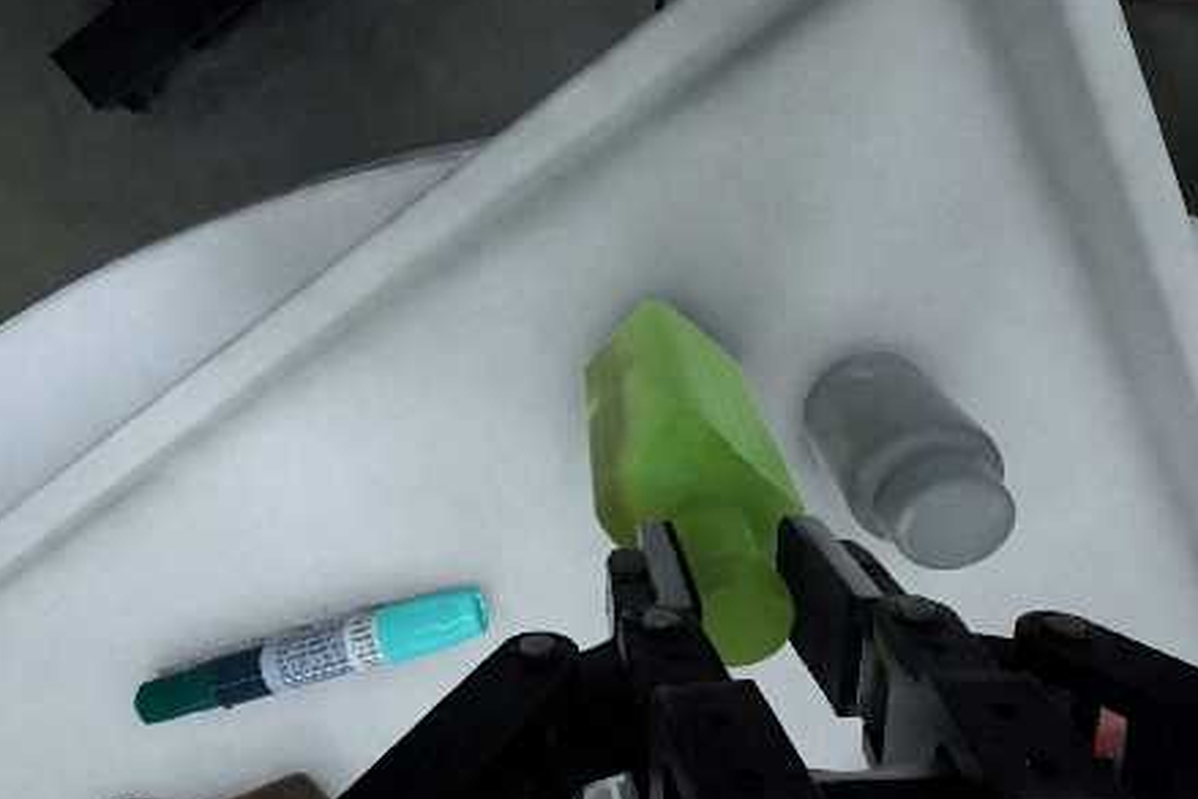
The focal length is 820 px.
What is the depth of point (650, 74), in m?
0.203
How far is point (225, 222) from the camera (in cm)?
24.7
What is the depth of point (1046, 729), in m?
0.087
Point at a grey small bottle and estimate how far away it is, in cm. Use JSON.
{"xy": [896, 467], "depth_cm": 22.2}
